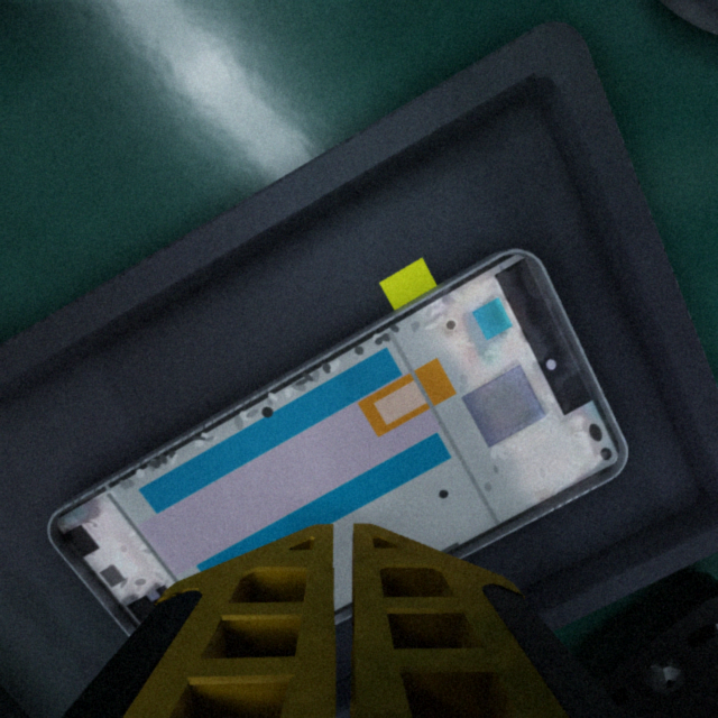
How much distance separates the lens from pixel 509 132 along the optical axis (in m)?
0.106

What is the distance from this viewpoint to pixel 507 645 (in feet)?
0.154

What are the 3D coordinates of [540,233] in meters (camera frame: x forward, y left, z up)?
(0.111, -0.052, 0.036)

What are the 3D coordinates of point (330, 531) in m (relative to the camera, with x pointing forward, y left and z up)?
(0.080, 0.006, -0.036)

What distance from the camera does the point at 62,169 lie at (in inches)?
4.25

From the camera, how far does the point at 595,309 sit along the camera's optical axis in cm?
11.5

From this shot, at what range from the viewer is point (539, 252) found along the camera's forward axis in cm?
11.2

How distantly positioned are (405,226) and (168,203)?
6.8 cm

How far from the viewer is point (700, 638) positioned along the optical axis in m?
0.126

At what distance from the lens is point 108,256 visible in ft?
0.369

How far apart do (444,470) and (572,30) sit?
4.63 inches

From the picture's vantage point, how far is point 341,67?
10.6 cm

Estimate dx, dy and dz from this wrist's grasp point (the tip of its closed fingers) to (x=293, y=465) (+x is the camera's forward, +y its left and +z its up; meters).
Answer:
(0.026, 0.016, 0.010)

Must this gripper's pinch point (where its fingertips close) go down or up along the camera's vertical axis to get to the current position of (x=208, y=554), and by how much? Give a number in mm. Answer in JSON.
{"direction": "down", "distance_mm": 19}

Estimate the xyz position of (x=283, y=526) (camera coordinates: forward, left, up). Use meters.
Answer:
(0.119, 0.023, -0.051)

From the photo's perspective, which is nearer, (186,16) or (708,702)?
(186,16)

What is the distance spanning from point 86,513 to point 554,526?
0.147 metres

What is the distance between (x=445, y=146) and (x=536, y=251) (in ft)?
0.128

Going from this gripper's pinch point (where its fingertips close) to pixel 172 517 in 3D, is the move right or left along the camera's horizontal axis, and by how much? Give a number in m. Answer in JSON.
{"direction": "left", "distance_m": 0.053}

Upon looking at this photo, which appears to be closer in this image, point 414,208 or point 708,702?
point 414,208

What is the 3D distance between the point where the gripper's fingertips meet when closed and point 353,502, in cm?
2.9

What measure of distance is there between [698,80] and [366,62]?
9.4 centimetres

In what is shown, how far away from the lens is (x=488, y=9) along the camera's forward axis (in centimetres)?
10.4

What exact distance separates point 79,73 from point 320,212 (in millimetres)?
74
